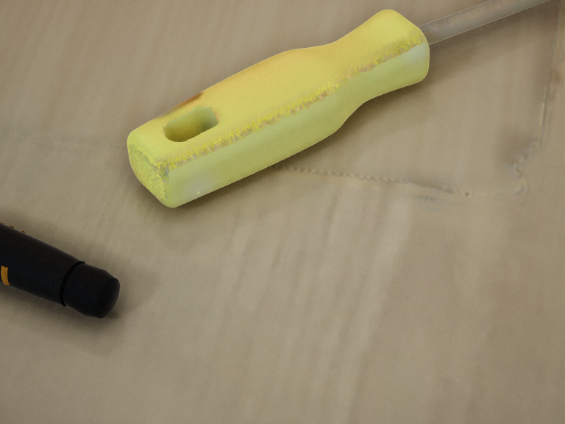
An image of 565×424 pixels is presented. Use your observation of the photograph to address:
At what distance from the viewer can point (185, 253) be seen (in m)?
0.400

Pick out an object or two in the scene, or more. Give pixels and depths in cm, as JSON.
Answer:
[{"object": "yellow screwdriver", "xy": [205, 141], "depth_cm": 40.1}]

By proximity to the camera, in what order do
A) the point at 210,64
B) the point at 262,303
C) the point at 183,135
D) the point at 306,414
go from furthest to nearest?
the point at 210,64 → the point at 183,135 → the point at 262,303 → the point at 306,414

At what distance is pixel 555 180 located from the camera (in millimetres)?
413

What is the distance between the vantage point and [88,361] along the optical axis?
0.376 m

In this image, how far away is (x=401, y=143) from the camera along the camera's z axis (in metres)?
0.425

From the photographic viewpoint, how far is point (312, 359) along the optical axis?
374 mm

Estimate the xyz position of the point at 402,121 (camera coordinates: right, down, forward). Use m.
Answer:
(0.033, -0.025, 0.432)

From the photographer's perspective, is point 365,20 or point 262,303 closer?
point 262,303

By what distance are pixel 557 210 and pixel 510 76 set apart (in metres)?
0.054

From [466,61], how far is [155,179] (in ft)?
0.335

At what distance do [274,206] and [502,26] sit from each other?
0.319 feet

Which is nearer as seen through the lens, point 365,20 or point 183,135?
point 183,135

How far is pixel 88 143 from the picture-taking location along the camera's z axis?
1.410ft

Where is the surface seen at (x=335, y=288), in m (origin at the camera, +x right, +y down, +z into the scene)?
(0.013, 0.019, 0.389)

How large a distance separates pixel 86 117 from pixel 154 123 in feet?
0.125

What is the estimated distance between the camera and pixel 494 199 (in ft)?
1.343

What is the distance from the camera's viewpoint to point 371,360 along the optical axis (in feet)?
1.224
